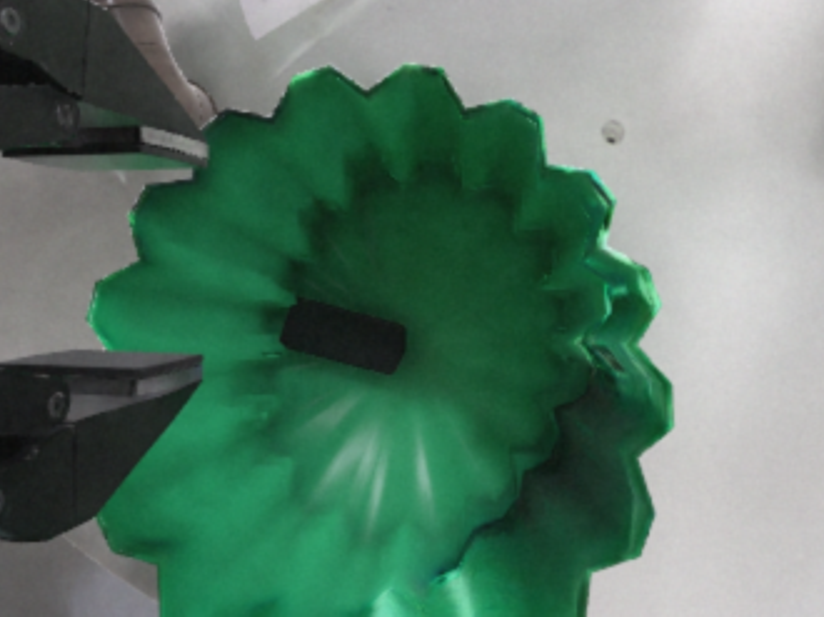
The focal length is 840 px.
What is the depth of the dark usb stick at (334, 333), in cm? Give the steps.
Real size ≈ 4.5 cm
Edges: (285, 320), (404, 352)
Size in the image = √((404 - 285)² + (352 - 320)²) = 123 px
Distance = focal length × real size / size in the image = 840 × 4.5 / 123 = 30.7 cm
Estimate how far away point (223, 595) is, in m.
0.236
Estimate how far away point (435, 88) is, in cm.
24.3
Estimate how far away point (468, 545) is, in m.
0.278
